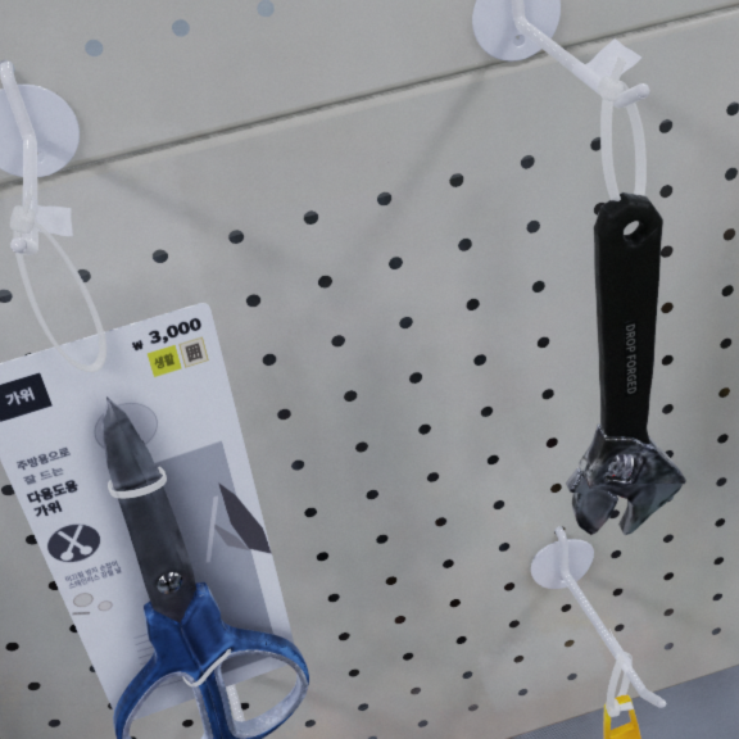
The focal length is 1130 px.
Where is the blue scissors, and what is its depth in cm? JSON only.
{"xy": [146, 598], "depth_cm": 40.7}
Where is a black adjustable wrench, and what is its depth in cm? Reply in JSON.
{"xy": [620, 458], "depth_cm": 42.1}
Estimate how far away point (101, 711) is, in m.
0.548
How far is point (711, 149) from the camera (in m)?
0.457
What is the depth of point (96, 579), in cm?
39.4
